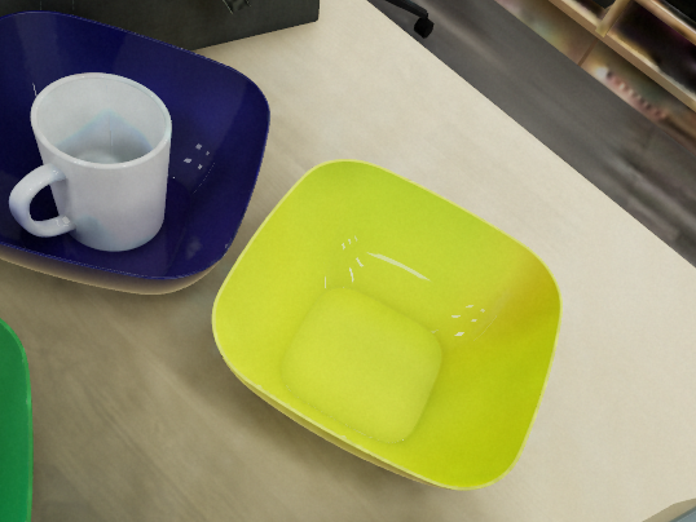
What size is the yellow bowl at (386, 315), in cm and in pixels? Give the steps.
Physical size ≈ 20.2 cm
Edge pixels: (248, 242), (540, 404)
Size in pixels = √((540 − 248)² + (404 − 242)²) = 334 px
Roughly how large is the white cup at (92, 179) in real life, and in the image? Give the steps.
Physical size ≈ 10.9 cm
Edge pixels: (79, 241), (116, 75)
Size in pixels = √((116 − 79)² + (241 − 75)²) = 170 px
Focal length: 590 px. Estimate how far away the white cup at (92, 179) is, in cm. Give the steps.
Depth = focal length × physical size ÷ size in pixels = 590 × 10.9 ÷ 170 = 37.8 cm
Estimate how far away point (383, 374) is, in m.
0.42
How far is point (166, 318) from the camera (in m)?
0.41
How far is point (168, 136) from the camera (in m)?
0.36
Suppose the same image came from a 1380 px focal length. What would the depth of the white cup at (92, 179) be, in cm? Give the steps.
Depth = focal length × physical size ÷ size in pixels = 1380 × 10.9 ÷ 170 = 88.5 cm
